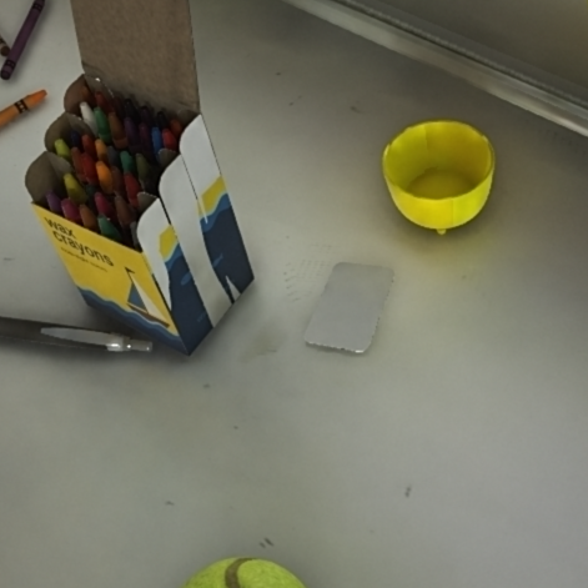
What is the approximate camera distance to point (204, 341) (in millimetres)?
516

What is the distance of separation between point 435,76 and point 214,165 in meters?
0.203

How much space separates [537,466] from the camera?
0.444 m

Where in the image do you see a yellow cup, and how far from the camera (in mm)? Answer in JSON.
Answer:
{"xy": [422, 159], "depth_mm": 547}

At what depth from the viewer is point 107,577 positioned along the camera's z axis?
449 mm

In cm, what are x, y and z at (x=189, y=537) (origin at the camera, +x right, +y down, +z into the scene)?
(-4.7, 10.9, 45.3)

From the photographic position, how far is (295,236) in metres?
0.548

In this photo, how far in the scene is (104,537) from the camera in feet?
1.510

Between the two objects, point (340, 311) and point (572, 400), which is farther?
point (340, 311)

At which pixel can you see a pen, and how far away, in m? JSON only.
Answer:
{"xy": [13, 330], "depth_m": 0.529}

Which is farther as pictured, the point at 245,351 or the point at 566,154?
the point at 566,154

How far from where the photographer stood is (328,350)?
0.500 metres

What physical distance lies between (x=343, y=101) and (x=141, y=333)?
19.4 centimetres

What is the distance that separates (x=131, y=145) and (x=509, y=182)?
0.211m

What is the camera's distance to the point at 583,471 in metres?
0.439

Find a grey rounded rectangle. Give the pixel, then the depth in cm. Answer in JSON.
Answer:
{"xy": [353, 310], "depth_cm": 50.9}

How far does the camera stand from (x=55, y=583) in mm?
451

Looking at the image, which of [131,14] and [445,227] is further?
[445,227]

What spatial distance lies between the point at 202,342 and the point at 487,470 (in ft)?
0.521

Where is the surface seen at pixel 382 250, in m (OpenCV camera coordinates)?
(0.047, -0.023, 0.532)
